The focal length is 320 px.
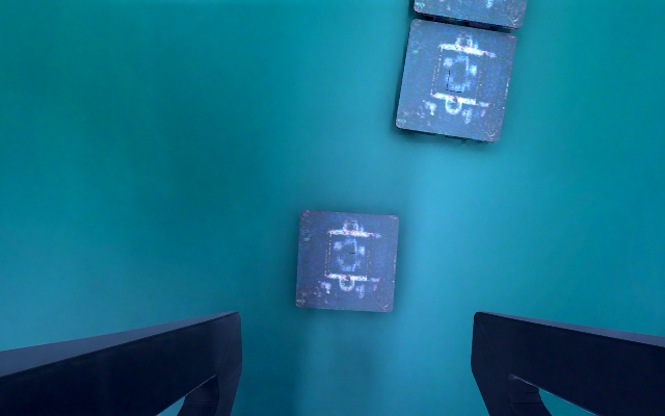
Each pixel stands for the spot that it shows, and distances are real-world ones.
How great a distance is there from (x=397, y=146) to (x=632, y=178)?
92 mm

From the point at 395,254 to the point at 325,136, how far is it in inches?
2.06

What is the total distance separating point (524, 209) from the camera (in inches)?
4.87

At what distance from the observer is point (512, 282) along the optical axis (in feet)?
0.420

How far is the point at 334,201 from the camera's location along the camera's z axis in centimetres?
12.3

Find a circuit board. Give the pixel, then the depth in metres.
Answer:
[339, 277], 0.122 metres

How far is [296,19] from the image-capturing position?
0.372 feet

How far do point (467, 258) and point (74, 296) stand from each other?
160mm

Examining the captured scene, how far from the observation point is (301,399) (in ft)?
0.446

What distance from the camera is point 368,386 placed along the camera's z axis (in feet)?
0.442

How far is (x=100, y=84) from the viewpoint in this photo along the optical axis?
0.383 ft

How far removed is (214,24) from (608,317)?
193 mm

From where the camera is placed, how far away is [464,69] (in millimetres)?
112

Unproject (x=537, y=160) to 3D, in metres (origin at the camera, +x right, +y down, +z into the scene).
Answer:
(0.079, -0.018, 0.121)

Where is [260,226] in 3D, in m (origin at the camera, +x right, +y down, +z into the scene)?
(-0.028, 0.007, 0.125)
